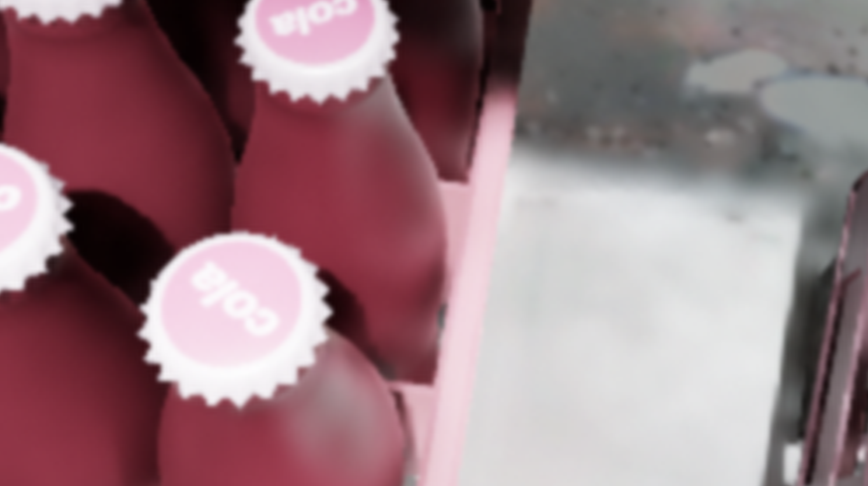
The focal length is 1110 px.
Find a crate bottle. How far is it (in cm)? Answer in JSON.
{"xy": [243, 393], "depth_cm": 17.8}
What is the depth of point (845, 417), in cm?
32.9
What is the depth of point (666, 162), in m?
0.471
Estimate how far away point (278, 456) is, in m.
0.206
